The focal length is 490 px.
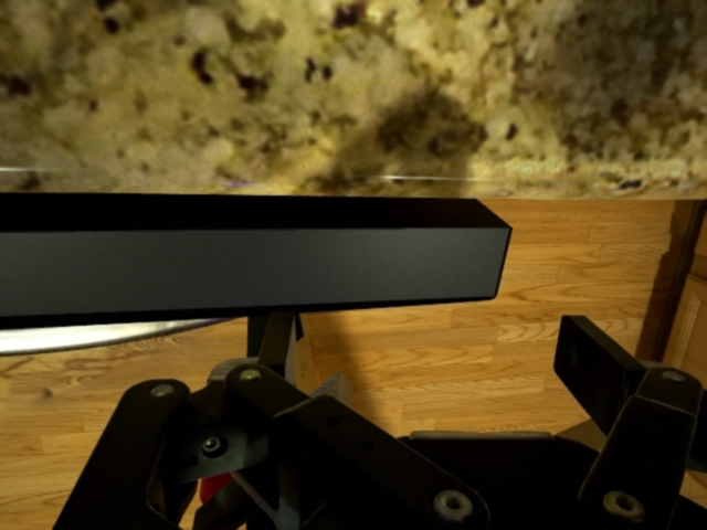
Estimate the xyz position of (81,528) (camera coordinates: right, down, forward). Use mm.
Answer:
(-41, 39, 73)

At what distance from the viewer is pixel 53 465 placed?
1.194 meters

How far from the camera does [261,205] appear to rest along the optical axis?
261mm

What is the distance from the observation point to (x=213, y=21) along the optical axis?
156mm

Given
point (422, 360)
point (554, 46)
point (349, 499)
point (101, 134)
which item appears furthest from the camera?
point (422, 360)

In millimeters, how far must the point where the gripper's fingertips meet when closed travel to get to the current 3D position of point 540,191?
79

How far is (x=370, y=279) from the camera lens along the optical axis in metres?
0.258

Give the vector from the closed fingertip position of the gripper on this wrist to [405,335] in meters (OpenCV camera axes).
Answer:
(0.113, 0.162, 1.096)

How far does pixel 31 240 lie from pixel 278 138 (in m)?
0.128

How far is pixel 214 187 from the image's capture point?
17.6cm

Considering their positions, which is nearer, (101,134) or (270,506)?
(270,506)

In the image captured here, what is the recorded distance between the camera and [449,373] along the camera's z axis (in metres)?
1.339

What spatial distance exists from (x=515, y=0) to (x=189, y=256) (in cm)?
17.4

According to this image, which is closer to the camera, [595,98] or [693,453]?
[693,453]

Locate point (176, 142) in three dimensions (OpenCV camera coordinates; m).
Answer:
(-0.061, -0.042, 0.166)

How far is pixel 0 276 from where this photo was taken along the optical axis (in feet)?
0.721

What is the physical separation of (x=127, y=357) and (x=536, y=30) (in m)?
1.171

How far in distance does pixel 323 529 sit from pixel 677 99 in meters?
0.213

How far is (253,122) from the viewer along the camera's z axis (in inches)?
6.64

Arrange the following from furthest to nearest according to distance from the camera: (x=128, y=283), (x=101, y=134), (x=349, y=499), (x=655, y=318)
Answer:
(x=655, y=318) > (x=128, y=283) > (x=101, y=134) > (x=349, y=499)

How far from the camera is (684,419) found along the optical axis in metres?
0.094

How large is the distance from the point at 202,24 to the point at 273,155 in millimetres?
46

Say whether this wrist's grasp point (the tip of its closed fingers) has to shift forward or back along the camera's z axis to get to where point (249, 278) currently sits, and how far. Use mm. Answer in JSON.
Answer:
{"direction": "forward", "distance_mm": 70}

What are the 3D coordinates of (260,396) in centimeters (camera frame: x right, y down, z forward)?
(-2.0, 2.9, 10.5)

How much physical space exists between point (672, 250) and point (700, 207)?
5.19 inches

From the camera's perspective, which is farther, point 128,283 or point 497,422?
point 497,422

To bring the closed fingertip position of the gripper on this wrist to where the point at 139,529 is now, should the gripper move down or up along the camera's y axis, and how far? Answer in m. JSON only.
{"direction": "down", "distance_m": 0.018}
